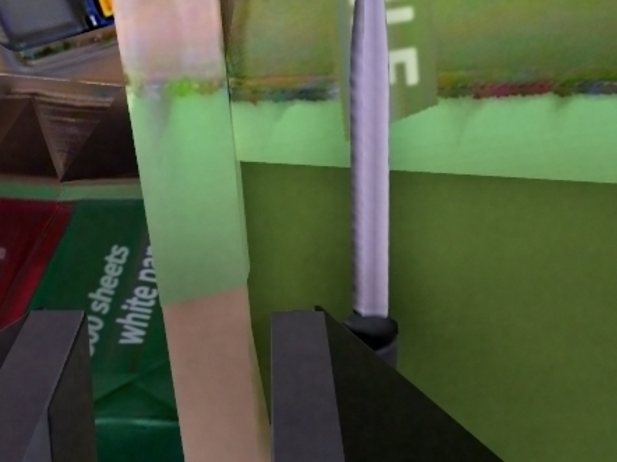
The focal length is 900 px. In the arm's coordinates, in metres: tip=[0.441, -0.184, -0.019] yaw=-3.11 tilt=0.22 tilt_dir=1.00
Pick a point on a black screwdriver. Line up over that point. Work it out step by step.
Black screwdriver: pixel (373, 233)
Where the gripper would land: (255, 158)
Offset right in the picture ≈ 0.023 m
Offset up in the picture ≈ -0.010 m
Picture right, in the arm's axes = (cos(yaw), sin(yaw)) = (cos(-3.11), sin(-3.11)) = (-1.000, -0.032)
Picture up, in the arm's axes = (-sin(yaw), cos(yaw)) = (0.032, -1.000)
Move = offset right × picture right + offset up × picture up = 0.023 × (-1.000, -0.032) + (-0.010) × (0.032, -1.000) = (-0.023, 0.009) m
New position = tip + move = (0.441, -0.184) + (-0.023, 0.009) = (0.418, -0.175) m
Length of the move = √((-0.023)² + 0.009²) = 0.025 m
Lined up before moving (within 0.02 m)? 0.025 ≥ 0.02, so no
